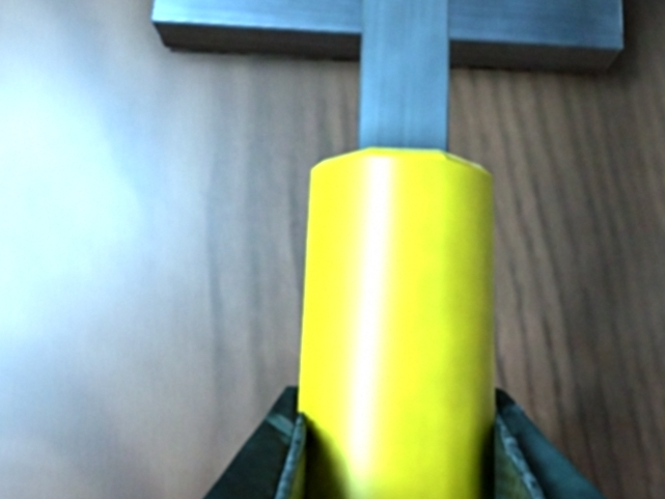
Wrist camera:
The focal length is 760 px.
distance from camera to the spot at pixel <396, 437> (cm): 7.9
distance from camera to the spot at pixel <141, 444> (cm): 16.9
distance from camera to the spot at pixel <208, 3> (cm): 17.4
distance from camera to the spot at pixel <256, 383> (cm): 17.1
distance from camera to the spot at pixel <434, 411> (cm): 8.0
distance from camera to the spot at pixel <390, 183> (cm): 8.4
